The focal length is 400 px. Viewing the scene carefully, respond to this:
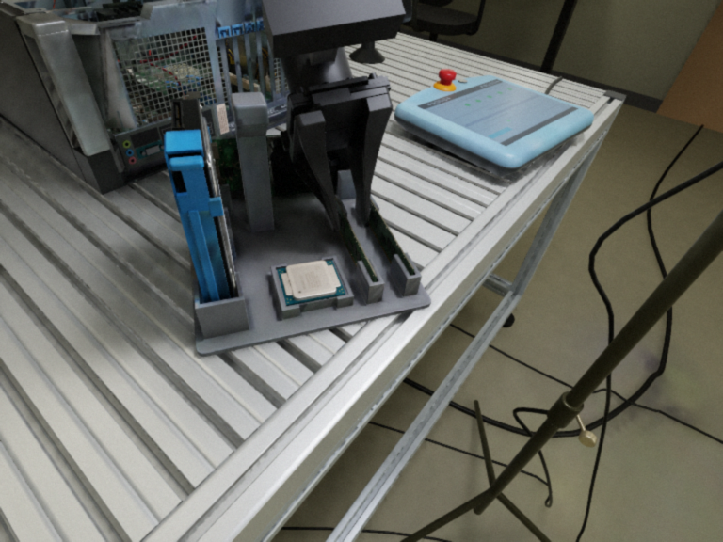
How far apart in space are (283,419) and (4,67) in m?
0.508

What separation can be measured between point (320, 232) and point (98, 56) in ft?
0.950

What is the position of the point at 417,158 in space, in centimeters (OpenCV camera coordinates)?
(8.2, -16.5, 59.4)

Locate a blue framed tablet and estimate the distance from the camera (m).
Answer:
[478,108], 0.619 m

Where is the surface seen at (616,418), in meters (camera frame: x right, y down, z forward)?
(0.720, 0.417, 1.143)

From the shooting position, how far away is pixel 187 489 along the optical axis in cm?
26.4

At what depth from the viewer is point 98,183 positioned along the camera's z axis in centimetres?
45.4

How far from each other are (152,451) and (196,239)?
150 mm

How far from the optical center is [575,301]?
4.822ft

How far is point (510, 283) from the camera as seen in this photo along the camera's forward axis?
4.238ft

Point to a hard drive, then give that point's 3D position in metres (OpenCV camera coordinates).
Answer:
[192, 147], at (-0.102, -0.074, 0.243)

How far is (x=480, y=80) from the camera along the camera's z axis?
0.716m

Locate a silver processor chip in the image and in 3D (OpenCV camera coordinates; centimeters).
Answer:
(306,284), at (-4.9, 1.2, 35.8)

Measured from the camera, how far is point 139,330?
335mm

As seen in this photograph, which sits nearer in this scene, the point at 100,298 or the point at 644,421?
the point at 100,298

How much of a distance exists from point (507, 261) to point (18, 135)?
149.4 centimetres

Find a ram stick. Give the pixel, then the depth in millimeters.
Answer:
(356, 246), 390 millimeters

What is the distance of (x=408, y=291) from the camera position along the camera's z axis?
0.375 m

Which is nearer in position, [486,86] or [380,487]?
[486,86]

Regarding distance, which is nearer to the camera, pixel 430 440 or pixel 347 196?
pixel 347 196

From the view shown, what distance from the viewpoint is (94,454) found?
0.864ft
